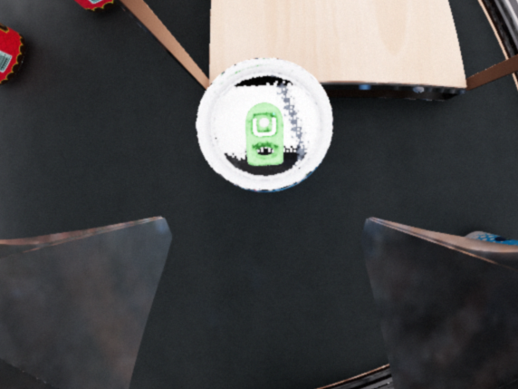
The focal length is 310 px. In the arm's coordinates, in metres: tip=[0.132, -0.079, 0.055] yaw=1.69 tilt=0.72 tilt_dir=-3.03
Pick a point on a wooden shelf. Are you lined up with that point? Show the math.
Wooden shelf: pixel (404, 26)
Going straight down, the gripper lands at: (274, 203)
Error right in the image ≈ 0.100 m
Error up in the image ≈ 0.138 m
Image right, in the arm's axes = (cos(yaw), sin(yaw)) = (cos(1.69), sin(1.69)) = (-0.119, 0.993)
Image up, in the arm's axes = (-sin(yaw), cos(yaw)) = (-0.993, -0.119)
Move = error right × image right + error up × image up = 0.100 × (-0.119, 0.993) + 0.138 × (-0.993, -0.119) = (-0.149, 0.083) m
New position = tip + move = (0.132, -0.079) + (-0.149, 0.083) = (-0.017, 0.004) m
Length of the move = √((-0.149)² + 0.083²) = 0.171 m
Lined up (within 0.02 m)? 0.171 ≥ 0.02, so no
